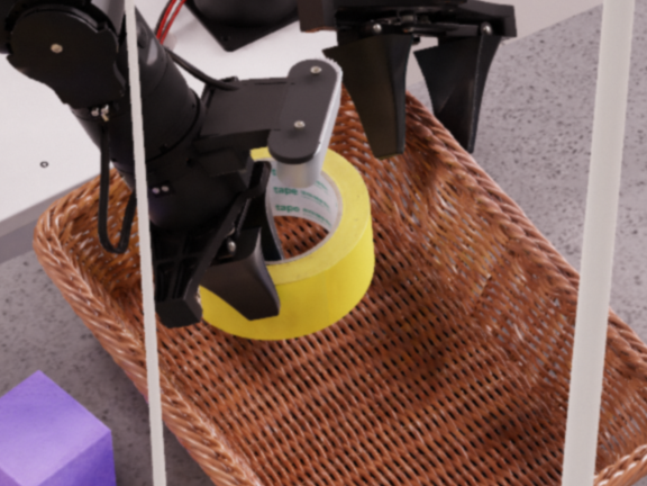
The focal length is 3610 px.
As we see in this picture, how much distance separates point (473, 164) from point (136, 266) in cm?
19.9

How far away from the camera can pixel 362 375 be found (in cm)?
200.6

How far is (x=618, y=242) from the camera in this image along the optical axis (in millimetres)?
2086

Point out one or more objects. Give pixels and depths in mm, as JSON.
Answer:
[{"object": "purple cube", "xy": [7, 461], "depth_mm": 1910}, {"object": "brown wicker basket", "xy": [213, 451], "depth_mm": 1908}]

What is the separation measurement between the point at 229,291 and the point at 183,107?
0.128m

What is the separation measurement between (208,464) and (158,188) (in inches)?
5.88

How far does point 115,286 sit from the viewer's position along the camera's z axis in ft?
6.702

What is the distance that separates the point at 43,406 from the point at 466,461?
0.231 meters

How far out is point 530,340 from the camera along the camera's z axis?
2.001 meters

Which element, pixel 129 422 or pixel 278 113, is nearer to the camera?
pixel 278 113

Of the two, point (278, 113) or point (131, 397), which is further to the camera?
point (131, 397)

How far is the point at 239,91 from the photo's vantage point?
1.878 meters

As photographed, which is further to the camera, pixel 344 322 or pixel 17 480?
pixel 344 322

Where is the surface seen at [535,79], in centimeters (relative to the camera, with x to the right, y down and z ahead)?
(12.7, -9.8, 217.1)

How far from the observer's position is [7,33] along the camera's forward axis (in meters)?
1.800

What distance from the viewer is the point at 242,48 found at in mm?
2298

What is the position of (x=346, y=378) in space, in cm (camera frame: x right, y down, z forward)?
(1.3, 7.5, 200.5)

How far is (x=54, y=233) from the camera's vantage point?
200.3 centimetres
